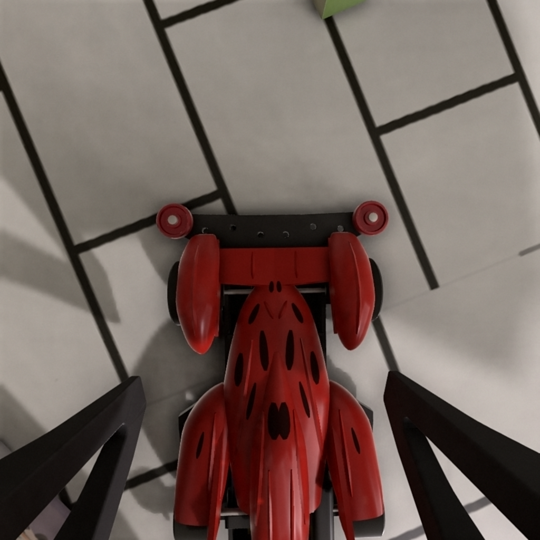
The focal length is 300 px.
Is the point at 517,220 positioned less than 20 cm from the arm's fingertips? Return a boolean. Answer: True
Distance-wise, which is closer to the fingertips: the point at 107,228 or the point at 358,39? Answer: point at 107,228
